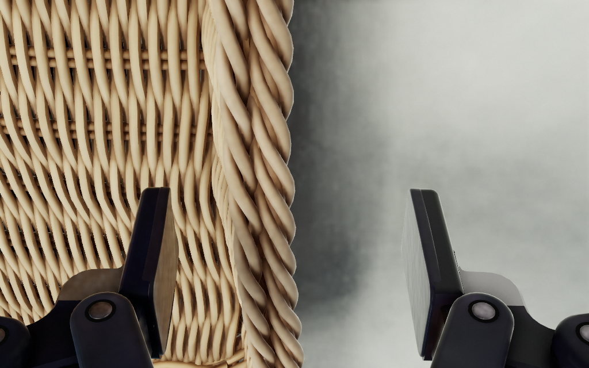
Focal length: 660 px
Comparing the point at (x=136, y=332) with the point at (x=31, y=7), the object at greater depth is the point at (x=31, y=7).
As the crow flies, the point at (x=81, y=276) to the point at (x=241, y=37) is 2.4 inches.
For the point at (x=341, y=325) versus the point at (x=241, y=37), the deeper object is the point at (x=341, y=325).
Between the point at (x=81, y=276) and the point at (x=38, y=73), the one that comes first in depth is the point at (x=81, y=276).
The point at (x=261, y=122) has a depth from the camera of 5.7 inches.
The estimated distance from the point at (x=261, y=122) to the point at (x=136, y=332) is 2.0 inches.
